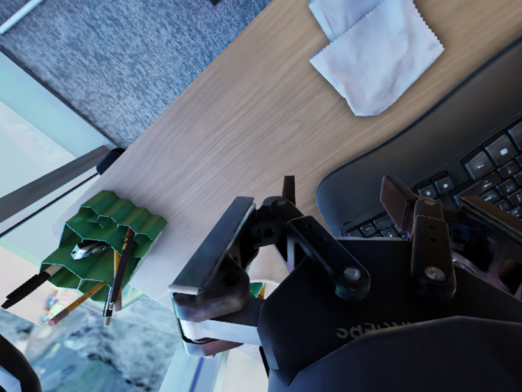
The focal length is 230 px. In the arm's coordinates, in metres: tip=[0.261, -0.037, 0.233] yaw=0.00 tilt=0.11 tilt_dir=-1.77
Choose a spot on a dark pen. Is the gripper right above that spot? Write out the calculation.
Dark pen: at (122, 272)
Where the gripper would land: (322, 126)
Error right in the image ≈ -0.258 m
Error up in the image ≈ -0.166 m
Image right, in the arm's axes = (cos(yaw), sin(yaw)) = (cos(0.00), sin(0.00)) = (1.000, 0.000)
Image up, in the arm's axes = (-sin(yaw), cos(yaw)) = (0.000, 1.000)
Move = error right × image right + error up × image up = -0.258 × (1.000, 0.000) + (-0.166) × (0.000, 1.000) = (-0.258, -0.166) m
Target = tip + move = (0.261, -0.037) + (-0.258, -0.166) = (0.003, -0.203) m
Length of the move = √((-0.258)² + (-0.166)²) = 0.307 m
Lined up (within 0.02 m)? 0.307 ≥ 0.02, so no
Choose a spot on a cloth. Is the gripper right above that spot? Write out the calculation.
Cloth: at (400, 45)
Where the gripper would land: (322, 126)
Error right in the image ≈ 0.073 m
Error up in the image ≈ 0.086 m
Image right, in the arm's axes = (cos(yaw), sin(yaw)) = (cos(0.00), sin(0.00)) = (1.000, 0.000)
Image up, in the arm's axes = (-sin(yaw), cos(yaw)) = (0.000, 1.000)
Move = error right × image right + error up × image up = 0.073 × (1.000, 0.000) + 0.086 × (0.000, 1.000) = (0.073, 0.086) m
Target = tip + move = (0.261, -0.037) + (0.073, 0.086) = (0.334, 0.049) m
Length of the move = √(0.073² + 0.086²) = 0.113 m
Lined up (within 0.02 m)? 0.113 ≥ 0.02, so no
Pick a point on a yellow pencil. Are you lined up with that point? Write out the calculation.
Yellow pencil: at (97, 286)
Where the gripper would land: (322, 126)
Error right in the image ≈ -0.293 m
Error up in the image ≈ -0.184 m
Image right, in the arm's axes = (cos(yaw), sin(yaw)) = (cos(0.00), sin(0.00)) = (1.000, 0.000)
Image up, in the arm's axes = (-sin(yaw), cos(yaw)) = (0.000, 1.000)
Move = error right × image right + error up × image up = -0.293 × (1.000, 0.000) + (-0.184) × (0.000, 1.000) = (-0.293, -0.184) m
Target = tip + move = (0.261, -0.037) + (-0.293, -0.184) = (-0.032, -0.221) m
Length of the move = √((-0.293)² + (-0.184)²) = 0.346 m
Lined up (within 0.02 m)? 0.346 ≥ 0.02, so no
